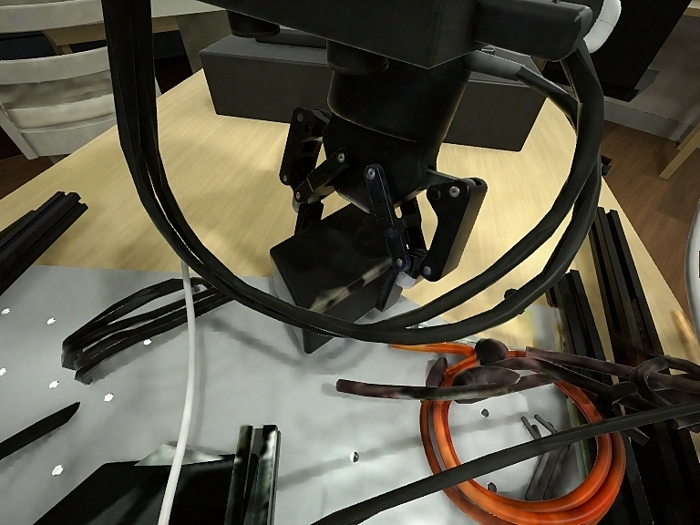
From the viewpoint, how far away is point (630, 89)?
1430 millimetres

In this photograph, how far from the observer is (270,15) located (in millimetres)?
99

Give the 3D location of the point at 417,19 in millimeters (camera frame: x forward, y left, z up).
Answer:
(68, -15, 54)

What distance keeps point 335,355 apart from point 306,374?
0.02 m

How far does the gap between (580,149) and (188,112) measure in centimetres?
58.1

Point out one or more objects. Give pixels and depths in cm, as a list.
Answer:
- dark grey bars (548, 492): 16.9 cm

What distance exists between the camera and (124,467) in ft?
0.53

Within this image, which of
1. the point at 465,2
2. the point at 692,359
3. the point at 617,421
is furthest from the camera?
the point at 692,359

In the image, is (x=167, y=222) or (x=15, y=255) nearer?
(x=167, y=222)

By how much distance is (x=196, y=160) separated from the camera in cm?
40.9

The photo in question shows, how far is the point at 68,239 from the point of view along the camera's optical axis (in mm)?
306

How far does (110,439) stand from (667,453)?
318mm

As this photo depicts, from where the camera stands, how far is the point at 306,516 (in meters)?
0.16

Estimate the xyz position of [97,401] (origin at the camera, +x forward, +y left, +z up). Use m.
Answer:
(0.195, 0.161, -0.089)

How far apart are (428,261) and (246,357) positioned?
144mm

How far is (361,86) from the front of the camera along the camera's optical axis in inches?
5.94

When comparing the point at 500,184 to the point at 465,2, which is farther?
the point at 500,184

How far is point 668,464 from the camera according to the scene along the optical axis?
16.5 cm
